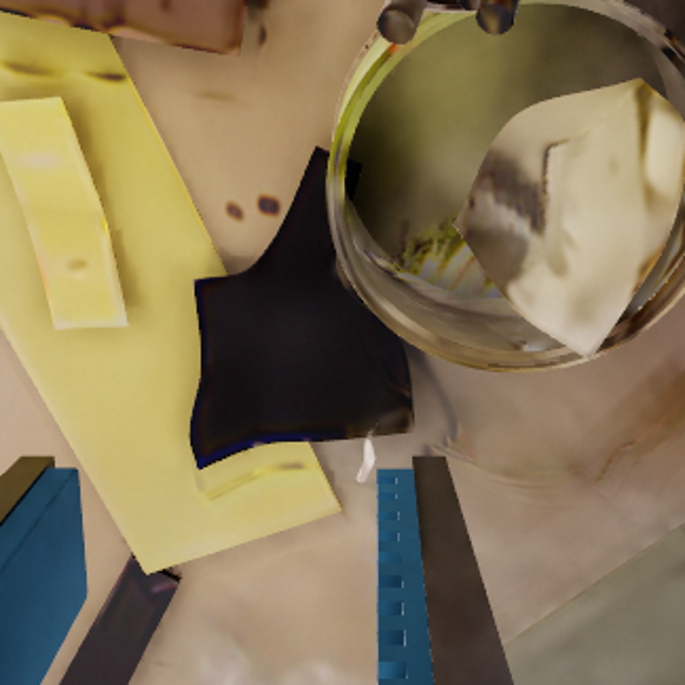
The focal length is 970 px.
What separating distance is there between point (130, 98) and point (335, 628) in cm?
18.3

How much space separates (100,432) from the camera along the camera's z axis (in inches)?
11.43

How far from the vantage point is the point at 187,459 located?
294 mm

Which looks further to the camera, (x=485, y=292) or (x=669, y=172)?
(x=485, y=292)

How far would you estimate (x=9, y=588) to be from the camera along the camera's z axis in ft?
0.283

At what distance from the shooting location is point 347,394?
27.7 centimetres

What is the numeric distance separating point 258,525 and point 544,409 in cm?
9.4

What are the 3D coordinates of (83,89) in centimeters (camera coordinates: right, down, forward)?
(-6.6, -6.4, 24.6)

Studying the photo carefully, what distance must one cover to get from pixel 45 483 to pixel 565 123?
14.9 cm

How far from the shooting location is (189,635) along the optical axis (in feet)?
1.076

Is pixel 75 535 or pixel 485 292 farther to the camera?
pixel 485 292

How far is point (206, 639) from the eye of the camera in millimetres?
329

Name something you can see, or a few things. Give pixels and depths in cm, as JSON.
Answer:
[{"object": "yellow strip", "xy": [47, 174], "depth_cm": 25.2}, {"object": "black scrap", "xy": [282, 339], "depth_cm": 27.0}, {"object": "cream paper scrap", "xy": [550, 252], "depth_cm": 21.8}]

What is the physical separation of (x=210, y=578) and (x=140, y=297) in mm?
100

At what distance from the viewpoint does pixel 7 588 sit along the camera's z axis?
8.6cm

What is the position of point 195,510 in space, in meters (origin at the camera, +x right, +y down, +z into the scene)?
(-0.045, 0.051, 0.301)

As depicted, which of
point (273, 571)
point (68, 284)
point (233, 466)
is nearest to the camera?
point (68, 284)

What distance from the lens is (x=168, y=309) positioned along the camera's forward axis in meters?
0.273
